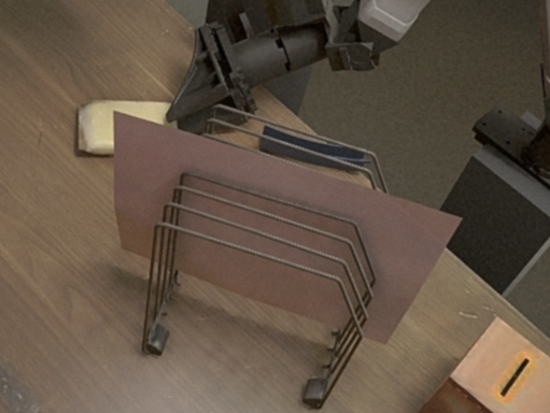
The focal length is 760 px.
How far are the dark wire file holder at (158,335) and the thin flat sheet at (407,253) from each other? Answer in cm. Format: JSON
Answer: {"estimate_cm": 25.8}
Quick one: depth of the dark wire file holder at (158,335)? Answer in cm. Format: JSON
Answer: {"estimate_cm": 72.5}
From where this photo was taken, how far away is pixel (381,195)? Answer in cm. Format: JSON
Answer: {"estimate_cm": 57.7}
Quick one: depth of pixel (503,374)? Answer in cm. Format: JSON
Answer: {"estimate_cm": 68.5}
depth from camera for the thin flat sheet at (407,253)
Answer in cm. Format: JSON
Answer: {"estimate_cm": 62.0}
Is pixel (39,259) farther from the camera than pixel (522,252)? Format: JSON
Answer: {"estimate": false}
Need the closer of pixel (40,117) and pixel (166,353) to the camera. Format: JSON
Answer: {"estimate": "pixel (166,353)"}
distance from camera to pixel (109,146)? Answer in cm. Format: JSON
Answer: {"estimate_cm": 85.1}
